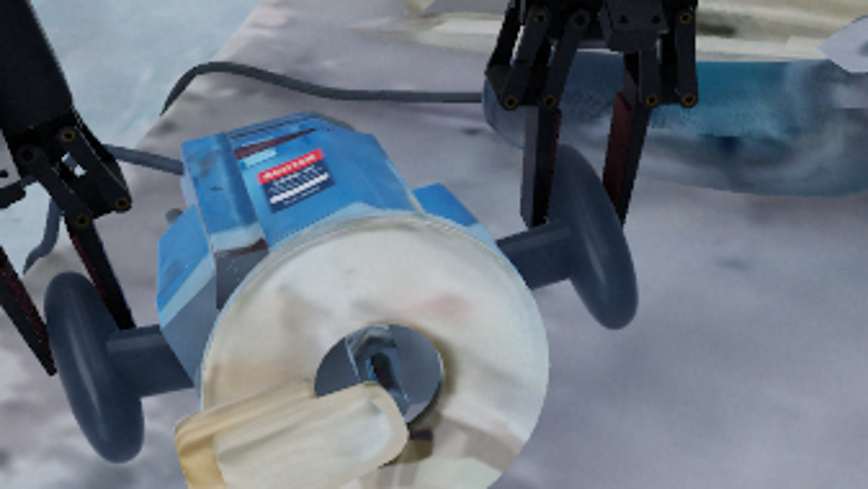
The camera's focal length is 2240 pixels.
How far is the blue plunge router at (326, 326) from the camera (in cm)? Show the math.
Real span ≈ 27.6 cm
Opposite edges: (64, 394), (628, 249)
Span in pixels = √((628 - 64)² + (394 - 249)²) = 582 px
Depth = focal length · real span / span in pixels = 2240 · 27.6 / 582 = 106.2 cm
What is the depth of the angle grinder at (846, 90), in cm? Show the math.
Real span ≈ 9.2 cm
Opposite edges: (839, 31), (859, 193)
Span in pixels = √((859 - 839)² + (193 - 31)²) = 163 px
Depth = focal length · real span / span in pixels = 2240 · 9.2 / 163 = 126.4 cm
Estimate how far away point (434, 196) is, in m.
1.16
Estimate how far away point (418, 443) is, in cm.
104.4
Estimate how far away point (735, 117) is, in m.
1.25
